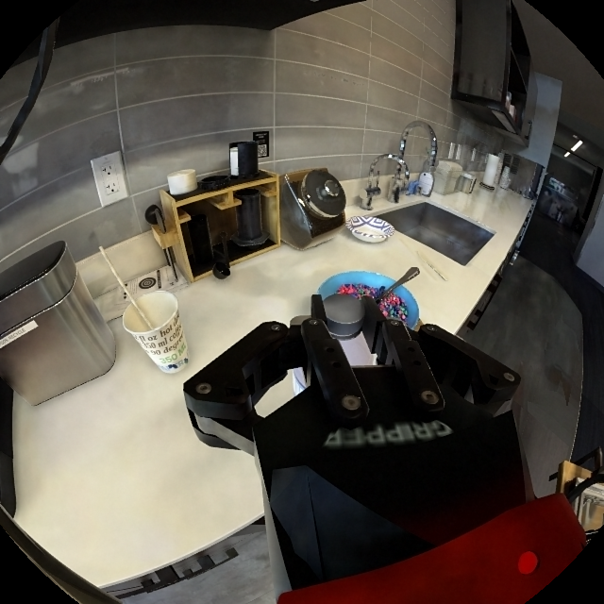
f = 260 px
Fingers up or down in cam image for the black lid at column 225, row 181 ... up
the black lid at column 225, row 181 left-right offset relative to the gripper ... left by 18 cm
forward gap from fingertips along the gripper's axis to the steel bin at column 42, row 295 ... 6 cm
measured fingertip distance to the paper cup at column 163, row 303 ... 30 cm
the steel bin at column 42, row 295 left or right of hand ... left
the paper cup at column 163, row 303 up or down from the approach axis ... down
